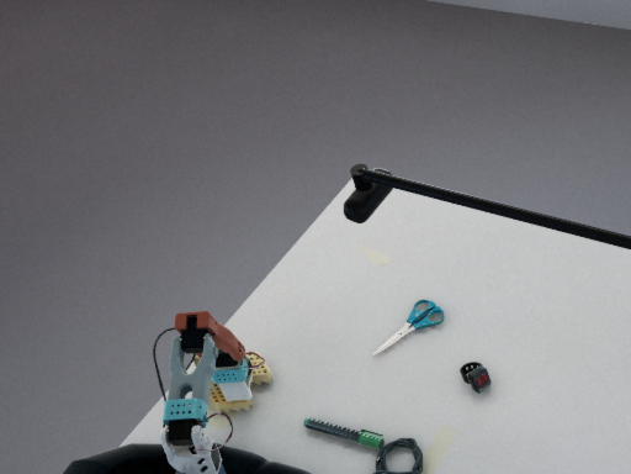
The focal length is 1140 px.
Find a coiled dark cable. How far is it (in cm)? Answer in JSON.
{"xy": [409, 444], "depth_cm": 159.1}
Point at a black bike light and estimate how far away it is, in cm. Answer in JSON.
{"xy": [482, 375], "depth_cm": 162.2}
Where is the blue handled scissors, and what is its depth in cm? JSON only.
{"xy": [401, 335], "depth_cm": 175.0}
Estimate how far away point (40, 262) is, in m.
3.371
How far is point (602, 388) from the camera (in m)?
1.587
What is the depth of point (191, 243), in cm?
324.9
